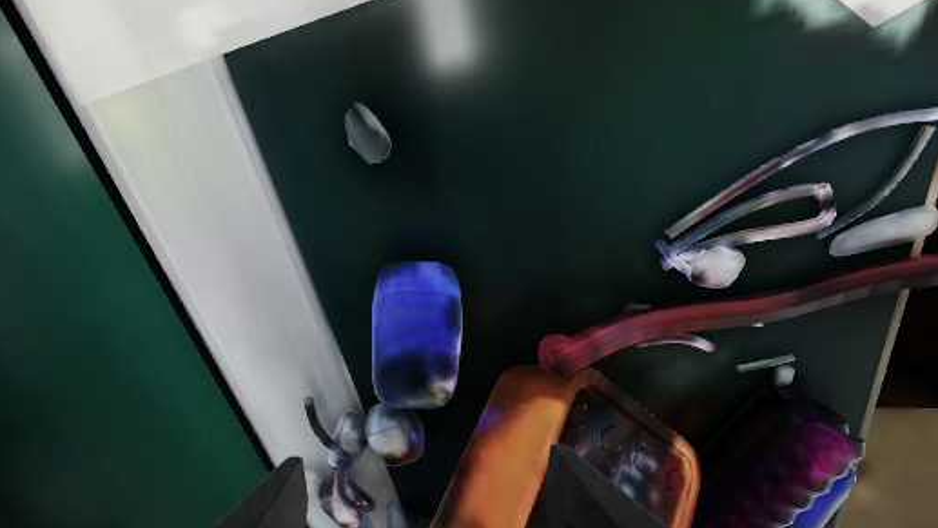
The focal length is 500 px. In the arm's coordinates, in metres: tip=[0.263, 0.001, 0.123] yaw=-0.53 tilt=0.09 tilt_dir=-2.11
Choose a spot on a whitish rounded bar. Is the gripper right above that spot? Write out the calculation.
Whitish rounded bar: at (866, 234)
Spot straight below the gripper: (421, 327)
Gap right in the picture ≈ 0.149 m
Gap up in the picture ≈ 0.015 m
Picture right, in the arm's axes = (cos(yaw), sin(yaw)) = (cos(-0.53), sin(-0.53)) = (0.863, -0.506)
Picture up, in the arm's axes = (-sin(yaw), cos(yaw)) = (0.506, 0.863)
Move = gap right × picture right + gap up × picture up = 0.149 × (0.863, -0.506) + 0.015 × (0.506, 0.863) = (0.136, -0.062) m
Goal = tip + move = (0.263, 0.001) + (0.136, -0.062) = (0.399, -0.061) m
Length of the move = √(0.136² + (-0.062)²) = 0.149 m
Lined up (within 0.02 m)? 0.149 ≥ 0.02, so no
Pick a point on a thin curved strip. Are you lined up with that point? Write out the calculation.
Thin curved strip: at (917, 115)
Spot straight below the gripper: (421, 327)
Gap right in the picture ≈ 0.147 m
Gap up in the picture ≈ 0.055 m
Picture right, in the arm's axes = (cos(yaw), sin(yaw)) = (cos(-0.53), sin(-0.53)) = (0.863, -0.506)
Picture up, in the arm's axes = (-sin(yaw), cos(yaw)) = (0.506, 0.863)
Move = gap right × picture right + gap up × picture up = 0.147 × (0.863, -0.506) + 0.055 × (0.506, 0.863) = (0.155, -0.027) m
Goal = tip + move = (0.263, 0.001) + (0.155, -0.027) = (0.418, -0.026) m
Length of the move = √(0.155² + (-0.027)²) = 0.157 m
Lined up (within 0.02 m)? 0.157 ≥ 0.02, so no
